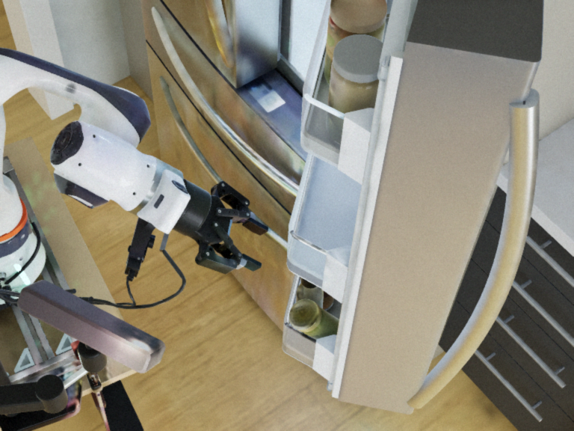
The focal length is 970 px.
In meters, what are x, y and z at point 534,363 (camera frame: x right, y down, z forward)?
(0.560, 0.334, 2.204)

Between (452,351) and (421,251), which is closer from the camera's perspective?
(421,251)

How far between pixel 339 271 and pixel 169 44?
3.379ft

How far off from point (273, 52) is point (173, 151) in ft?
2.39

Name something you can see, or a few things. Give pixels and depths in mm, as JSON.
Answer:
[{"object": "open fridge door", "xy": [439, 124], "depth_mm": 1007}]

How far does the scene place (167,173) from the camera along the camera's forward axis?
1385 mm

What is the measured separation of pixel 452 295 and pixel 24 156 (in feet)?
3.76

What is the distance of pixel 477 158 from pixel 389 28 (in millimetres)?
170

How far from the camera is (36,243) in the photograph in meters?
1.78

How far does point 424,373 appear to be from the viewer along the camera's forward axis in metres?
1.49

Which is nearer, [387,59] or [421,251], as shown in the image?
[387,59]

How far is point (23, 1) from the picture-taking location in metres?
2.64

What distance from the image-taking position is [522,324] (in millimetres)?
2158

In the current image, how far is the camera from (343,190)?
148.5 cm

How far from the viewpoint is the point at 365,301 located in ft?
4.40

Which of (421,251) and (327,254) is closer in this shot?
(421,251)

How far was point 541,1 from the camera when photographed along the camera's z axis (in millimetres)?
954

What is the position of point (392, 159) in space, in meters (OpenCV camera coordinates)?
(0.115, -0.062, 1.070)
